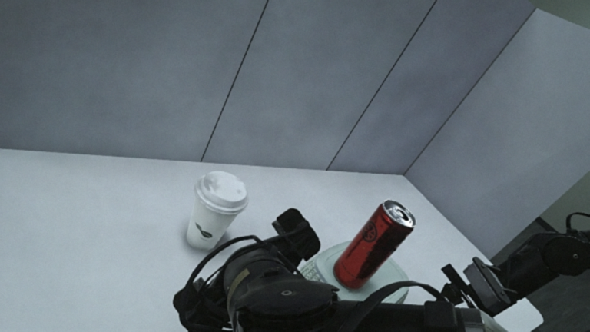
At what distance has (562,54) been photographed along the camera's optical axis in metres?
0.94

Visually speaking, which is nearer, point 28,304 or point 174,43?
point 28,304

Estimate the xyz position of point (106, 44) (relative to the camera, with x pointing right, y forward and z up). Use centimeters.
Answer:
(-30.3, 54.8, 19.6)

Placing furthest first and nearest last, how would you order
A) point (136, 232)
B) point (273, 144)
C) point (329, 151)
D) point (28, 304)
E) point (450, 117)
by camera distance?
1. point (450, 117)
2. point (329, 151)
3. point (273, 144)
4. point (136, 232)
5. point (28, 304)

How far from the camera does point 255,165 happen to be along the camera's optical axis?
89.0 cm

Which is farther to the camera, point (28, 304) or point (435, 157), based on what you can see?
point (435, 157)

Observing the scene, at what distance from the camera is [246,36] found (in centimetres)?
64.6

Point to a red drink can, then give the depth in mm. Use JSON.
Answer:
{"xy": [357, 266], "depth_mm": 504}

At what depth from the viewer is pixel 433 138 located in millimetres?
1212

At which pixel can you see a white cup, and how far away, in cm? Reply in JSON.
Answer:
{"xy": [214, 204], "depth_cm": 52.5}

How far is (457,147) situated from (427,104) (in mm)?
202

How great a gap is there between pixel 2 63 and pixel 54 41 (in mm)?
79

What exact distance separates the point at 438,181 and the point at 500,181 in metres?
0.20

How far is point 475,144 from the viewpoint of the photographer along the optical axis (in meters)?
1.10

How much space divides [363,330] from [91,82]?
23.72 inches

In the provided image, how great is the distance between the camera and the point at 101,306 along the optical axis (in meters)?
0.45

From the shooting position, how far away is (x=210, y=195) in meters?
0.53

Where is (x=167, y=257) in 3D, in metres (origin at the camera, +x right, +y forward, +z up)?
(-0.207, 0.555, -0.149)

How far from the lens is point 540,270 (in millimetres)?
514
